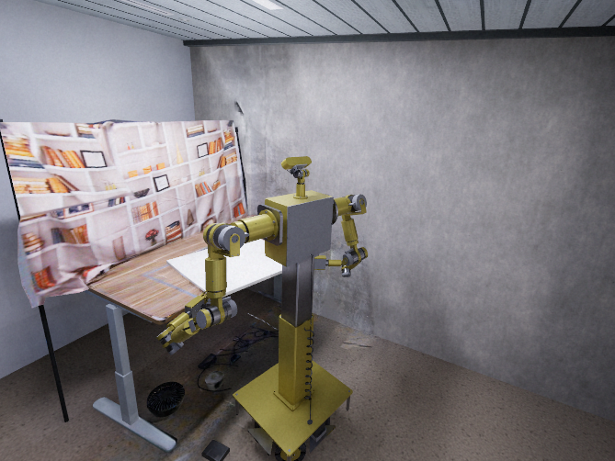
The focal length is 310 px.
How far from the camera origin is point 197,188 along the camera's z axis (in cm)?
255.7

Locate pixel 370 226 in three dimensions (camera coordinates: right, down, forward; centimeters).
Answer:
(55.2, -5.1, 251.0)

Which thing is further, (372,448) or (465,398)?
(465,398)

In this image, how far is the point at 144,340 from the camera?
2833 millimetres

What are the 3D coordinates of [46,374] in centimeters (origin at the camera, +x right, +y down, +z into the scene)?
(-174.6, 96.2, 254.0)

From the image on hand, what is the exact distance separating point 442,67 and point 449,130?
420 mm

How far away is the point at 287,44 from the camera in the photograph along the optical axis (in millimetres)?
2418

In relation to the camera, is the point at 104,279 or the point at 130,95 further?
the point at 130,95

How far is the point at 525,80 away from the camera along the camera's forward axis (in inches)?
64.06

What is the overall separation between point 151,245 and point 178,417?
3.606ft

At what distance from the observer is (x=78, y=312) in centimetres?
281.7

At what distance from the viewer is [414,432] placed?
6.489ft

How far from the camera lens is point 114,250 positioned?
2.11 meters

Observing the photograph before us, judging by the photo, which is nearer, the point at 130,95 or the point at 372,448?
the point at 372,448

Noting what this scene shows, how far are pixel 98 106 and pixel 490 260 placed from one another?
3.12 m

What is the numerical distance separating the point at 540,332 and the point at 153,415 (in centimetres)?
261.2

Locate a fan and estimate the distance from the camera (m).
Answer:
[164,401], 2.182 m

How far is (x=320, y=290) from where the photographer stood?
3.00m
